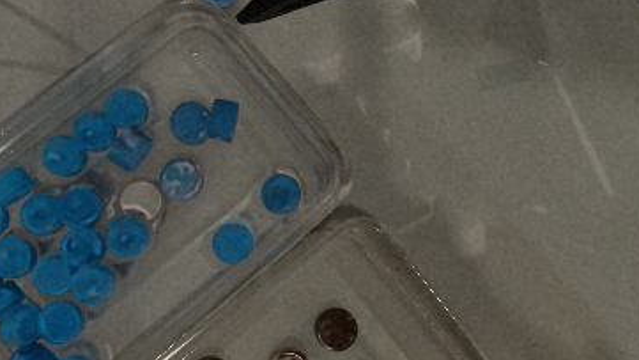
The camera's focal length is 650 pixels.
The z-distance from the camera to point (423, 121) is 32.9 centimeters.
The distance between the lens and point (524, 327) is 32.1 centimeters.
Between point (445, 151) and point (469, 169), the distance is 1.5 centimeters.
Measured point to point, point (82, 217) and point (41, 50) are 8.6 centimeters apart.
Point (445, 151) sits 32.8 centimeters from the camera.
The depth of point (82, 217) is 29.5 centimeters.
